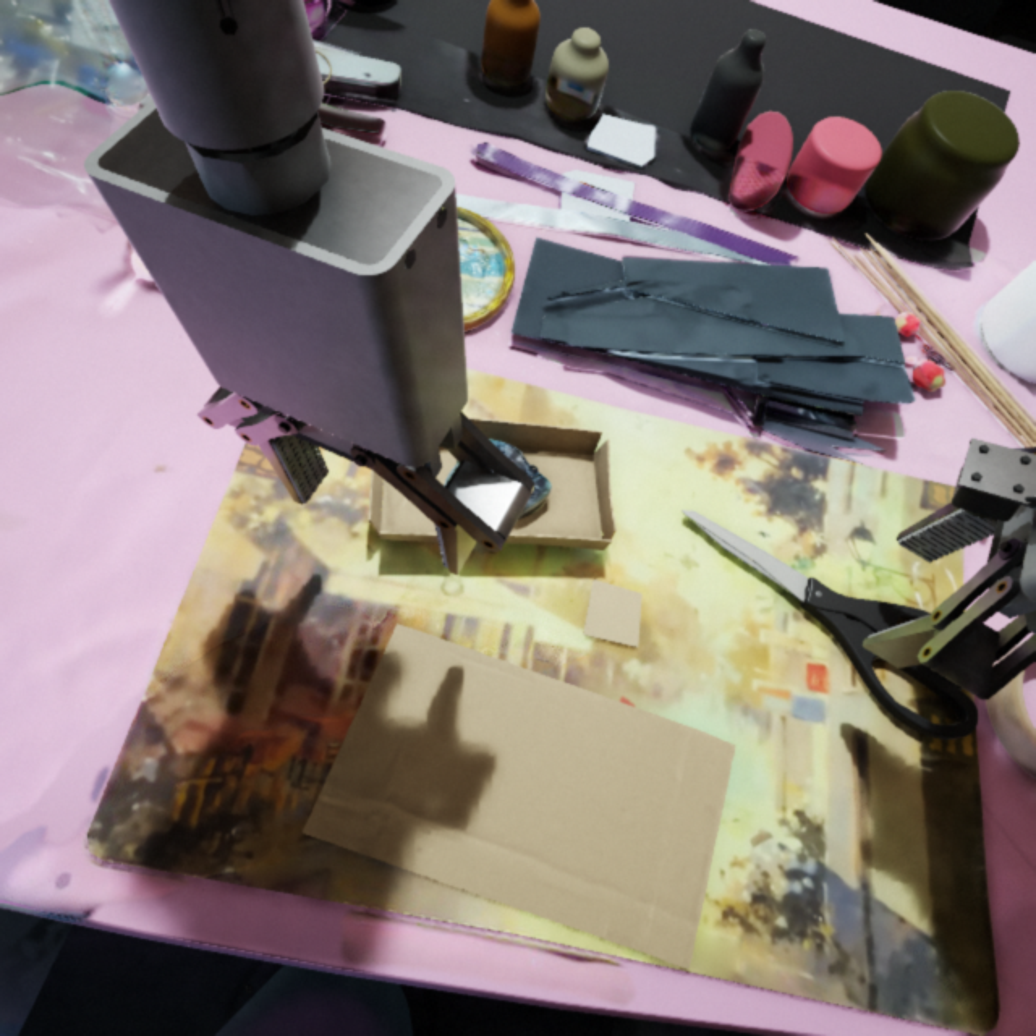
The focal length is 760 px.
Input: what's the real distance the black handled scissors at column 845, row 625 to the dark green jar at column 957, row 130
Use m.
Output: 0.398
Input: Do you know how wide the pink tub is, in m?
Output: 0.057
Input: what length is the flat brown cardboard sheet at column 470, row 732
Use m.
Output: 0.206
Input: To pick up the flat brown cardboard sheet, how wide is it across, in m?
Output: 0.117
